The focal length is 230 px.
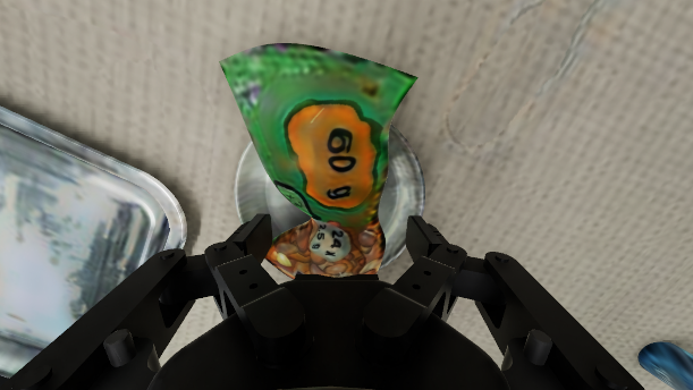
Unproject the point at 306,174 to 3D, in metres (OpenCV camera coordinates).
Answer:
(-0.023, -0.013, 0.137)

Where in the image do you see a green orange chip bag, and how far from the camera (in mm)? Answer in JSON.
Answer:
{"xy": [315, 144], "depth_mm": 129}

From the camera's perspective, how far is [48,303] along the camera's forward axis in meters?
0.223

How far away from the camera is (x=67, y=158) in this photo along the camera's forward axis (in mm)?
181

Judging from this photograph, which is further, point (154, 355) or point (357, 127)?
point (357, 127)

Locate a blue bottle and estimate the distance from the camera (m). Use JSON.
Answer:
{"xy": [679, 362], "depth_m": 0.225}

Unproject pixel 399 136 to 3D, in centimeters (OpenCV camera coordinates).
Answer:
(3.7, -4.1, 16.1)

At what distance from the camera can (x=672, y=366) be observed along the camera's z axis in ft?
0.745

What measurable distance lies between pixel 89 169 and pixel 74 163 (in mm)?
11

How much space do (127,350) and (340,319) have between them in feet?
0.182

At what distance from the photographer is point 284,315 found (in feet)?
0.189

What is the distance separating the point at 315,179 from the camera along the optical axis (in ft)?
0.446

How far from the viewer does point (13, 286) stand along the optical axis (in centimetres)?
21.6

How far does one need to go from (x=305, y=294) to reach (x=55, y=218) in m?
0.257

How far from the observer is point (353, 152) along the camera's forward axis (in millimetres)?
131

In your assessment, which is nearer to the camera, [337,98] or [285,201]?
[337,98]

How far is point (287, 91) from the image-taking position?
0.124m

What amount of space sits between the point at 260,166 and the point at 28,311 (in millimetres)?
276
